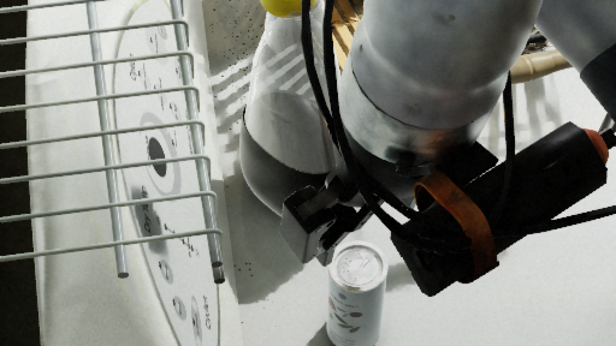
> what is distance of the spot at (6, 314) to the camera
Answer in inches.
88 in.
> Taking depth into account, what's the distance between the spot at (413, 216) and the spot at (141, 112)? Answer in inches.
14 in.
> Quick one: depth of the spot at (317, 230)? Answer in inches.
37 in.
> Distance of the spot at (365, 302) from the lens? Answer in inches.
44 in.
> How far into the scene is the spot at (413, 216), counting from the camera? Answer in inches.
33 in.
> Tell me how far into the scene the spot at (332, 246) sits, measured from the camera. Answer in inches.
40 in.
> Looking at this photo, what's the depth of the spot at (141, 112)? Answer in inches.
45 in.
